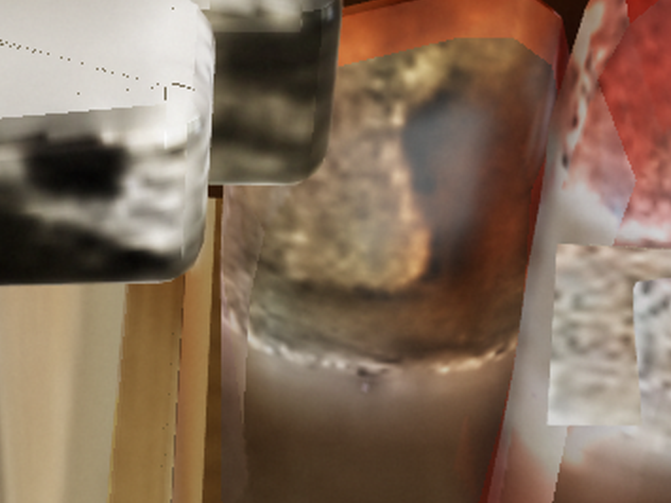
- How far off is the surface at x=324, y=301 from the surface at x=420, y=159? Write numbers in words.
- twenty-five millimetres
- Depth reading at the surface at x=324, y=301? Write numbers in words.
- three hundred forty-six millimetres
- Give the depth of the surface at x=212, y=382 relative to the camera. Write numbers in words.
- four hundred ninety-two millimetres
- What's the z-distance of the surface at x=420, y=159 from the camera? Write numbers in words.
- three hundred thirty-six millimetres
